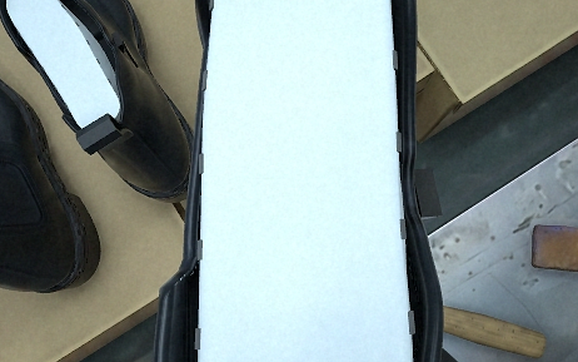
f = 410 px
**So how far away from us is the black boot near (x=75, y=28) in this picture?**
Approx. 23.6 cm.

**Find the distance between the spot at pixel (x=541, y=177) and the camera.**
Approx. 47.1 cm.

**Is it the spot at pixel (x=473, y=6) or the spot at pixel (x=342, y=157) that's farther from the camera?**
The spot at pixel (x=473, y=6).

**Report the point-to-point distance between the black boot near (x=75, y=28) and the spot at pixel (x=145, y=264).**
Approx. 20.3 cm.

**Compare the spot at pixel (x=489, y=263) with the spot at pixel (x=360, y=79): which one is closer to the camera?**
The spot at pixel (x=360, y=79).

